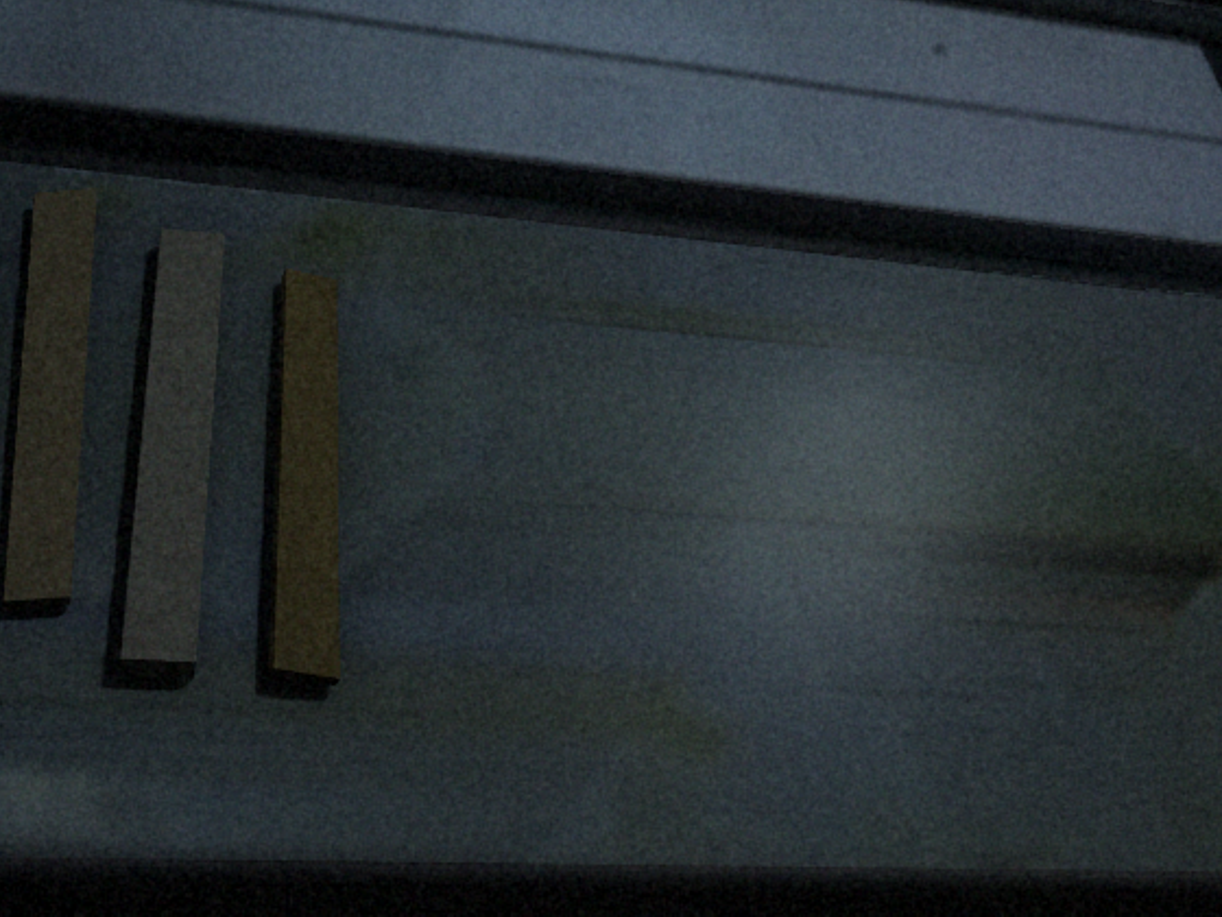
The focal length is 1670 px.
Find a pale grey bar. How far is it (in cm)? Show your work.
Location: (175, 623)
Edges: (140, 451), (209, 458)
Size in the image = sqrt((209 - 140)^2 + (458 - 451)^2) = 69 px
Real size ≈ 1.2 cm
Depth = focal length * real size / size in the image = 1670 * 1.2 / 69 = 29.0 cm
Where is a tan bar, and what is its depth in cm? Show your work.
Location: (44, 356)
Edges: (17, 396), (82, 400)
Size in the image = sqrt((82 - 17)^2 + (400 - 396)^2) = 65 px
Real size ≈ 1.1 cm
Depth = focal length * real size / size in the image = 1670 * 1.1 / 65 = 28.3 cm
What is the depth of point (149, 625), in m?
0.272
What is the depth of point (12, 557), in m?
0.274
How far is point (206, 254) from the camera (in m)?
0.316
